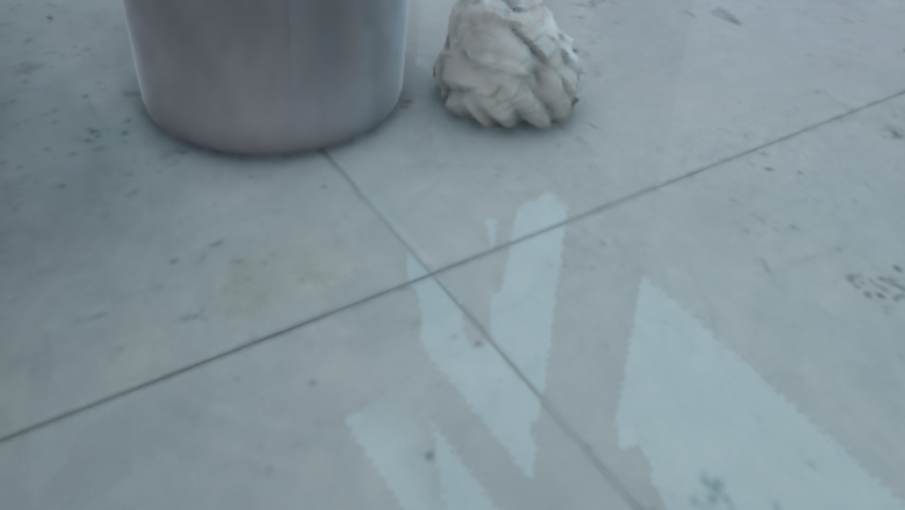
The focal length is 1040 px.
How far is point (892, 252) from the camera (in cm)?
63.7
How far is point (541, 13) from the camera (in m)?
0.704
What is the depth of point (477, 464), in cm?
48.5
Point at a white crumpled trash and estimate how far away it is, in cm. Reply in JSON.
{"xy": [524, 63], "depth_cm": 69.3}
